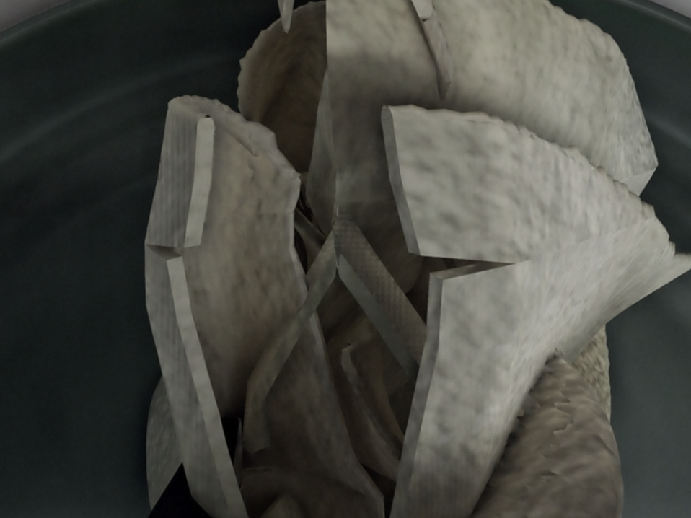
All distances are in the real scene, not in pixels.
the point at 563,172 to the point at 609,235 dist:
1.6 centimeters
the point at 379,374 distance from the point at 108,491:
9.6 centimeters
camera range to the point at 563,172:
8.8 centimeters
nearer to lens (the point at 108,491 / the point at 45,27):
The point at 45,27
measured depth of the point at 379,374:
10.0 centimeters
